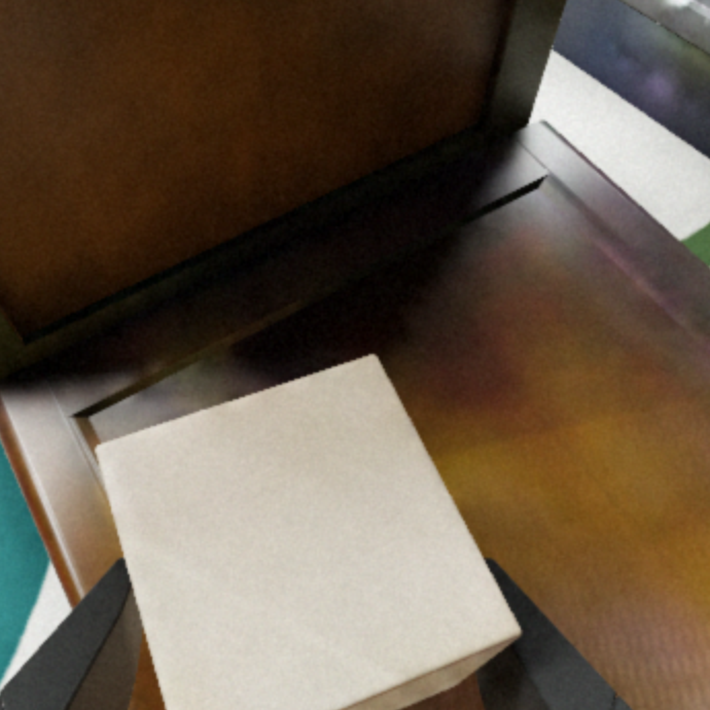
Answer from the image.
how far away is the point at <108, 404> from the camera in this shot
A) 13 centimeters B) 19 centimeters C) 9 centimeters D) 7 centimeters
Answer: B
how far away is the point at <198, 210> from the camera in this shot
A) 19 centimeters B) 13 centimeters
Answer: A
how far away is the point at <447, 702> from the camera in this shot
A) 15 centimeters B) 6 centimeters C) 10 centimeters D) 4 centimeters
Answer: A
how far away is the point at <334, 126> from the camera in this shot
A) 10 centimeters B) 19 centimeters C) 37 centimeters D) 70 centimeters
Answer: B
how far away is the point at <616, 700> from the camera in this shot
A) 10 centimeters B) 20 centimeters C) 39 centimeters D) 77 centimeters
Answer: A
